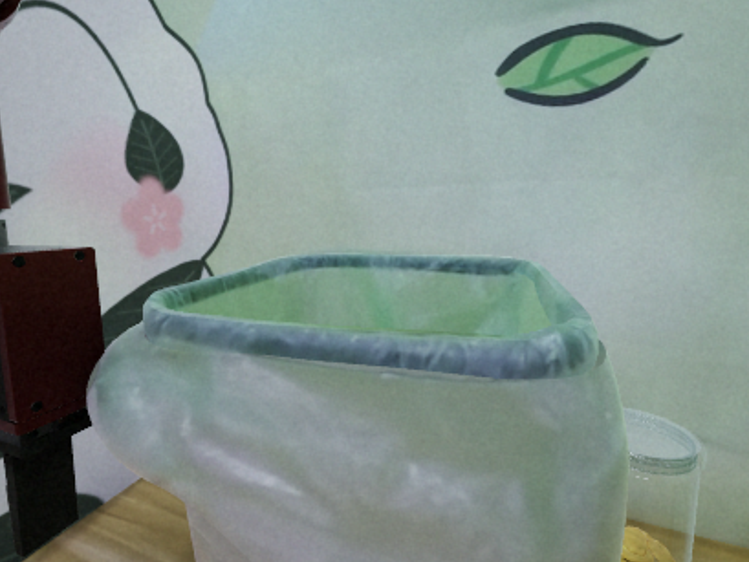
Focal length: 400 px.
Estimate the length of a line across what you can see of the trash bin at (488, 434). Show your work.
Real size ≈ 16.8 cm
Edge pixels: (173, 494), (627, 494)
Size in pixels = 627 − 173 = 454 px
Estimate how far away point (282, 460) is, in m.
0.146
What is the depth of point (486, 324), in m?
0.330
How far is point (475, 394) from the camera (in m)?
0.136
